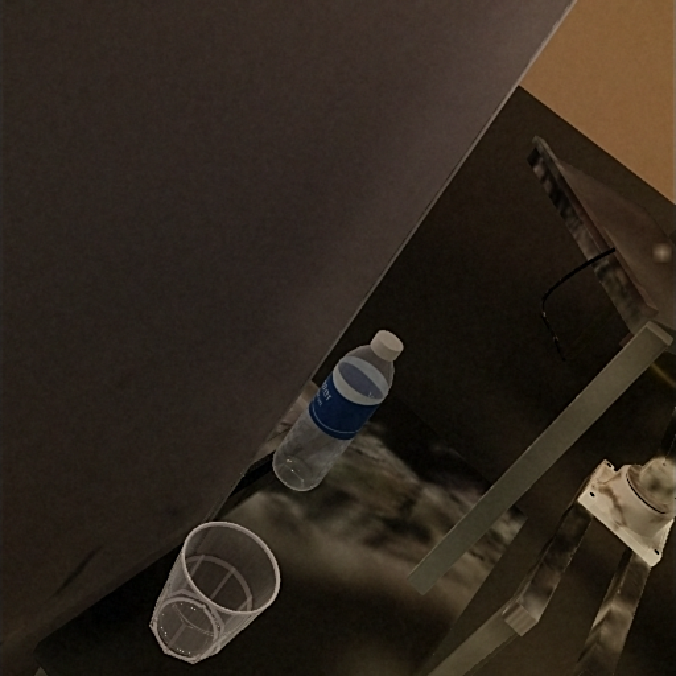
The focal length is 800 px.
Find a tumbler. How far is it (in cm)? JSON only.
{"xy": [226, 565], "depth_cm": 68.0}
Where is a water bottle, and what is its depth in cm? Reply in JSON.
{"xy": [358, 382], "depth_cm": 78.6}
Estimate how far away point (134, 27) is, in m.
0.25
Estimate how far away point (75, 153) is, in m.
0.27
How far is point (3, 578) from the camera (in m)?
0.51
